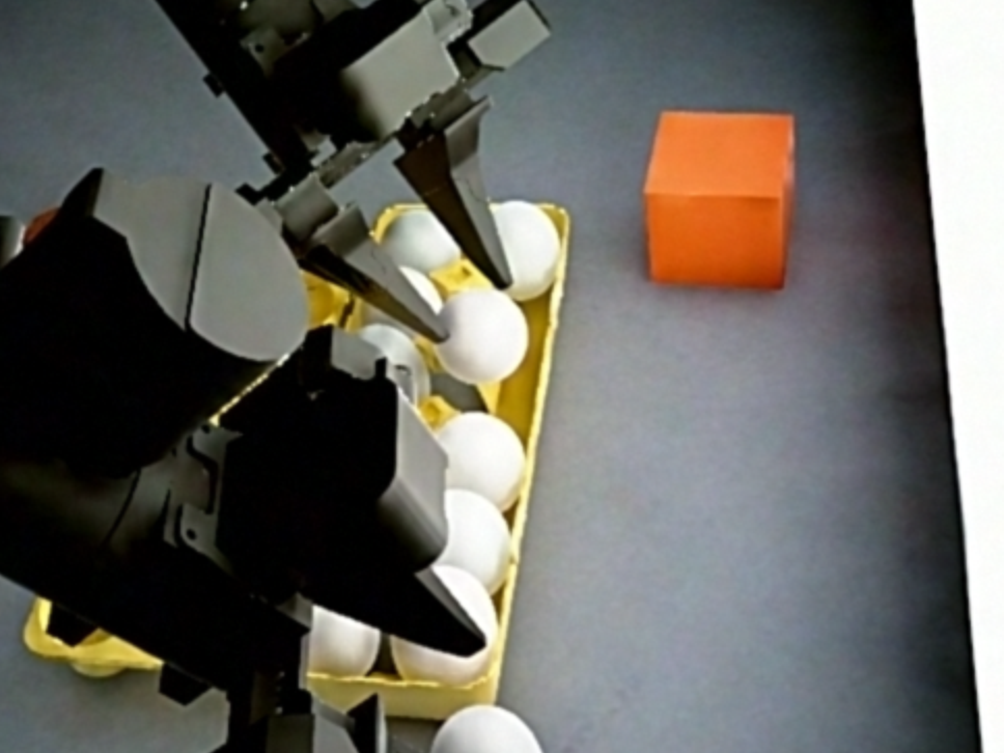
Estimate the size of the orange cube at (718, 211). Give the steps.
Physical size ≈ 8.0 cm
Edge pixels: (717, 286), (721, 114)
Size in pixels = sqrt((721 - 717)^2 + (286 - 114)^2) = 172 px
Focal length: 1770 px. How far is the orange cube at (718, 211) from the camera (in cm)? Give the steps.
Distance from the camera = focal length * physical size / size in pixels = 1770 * 8.0 / 172 = 82.3 cm
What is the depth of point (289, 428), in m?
0.51
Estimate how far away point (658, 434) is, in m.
0.76
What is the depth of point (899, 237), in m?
0.83
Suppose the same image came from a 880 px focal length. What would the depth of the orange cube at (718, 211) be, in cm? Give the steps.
Distance from the camera = focal length * physical size / size in pixels = 880 * 8.0 / 172 = 40.9 cm
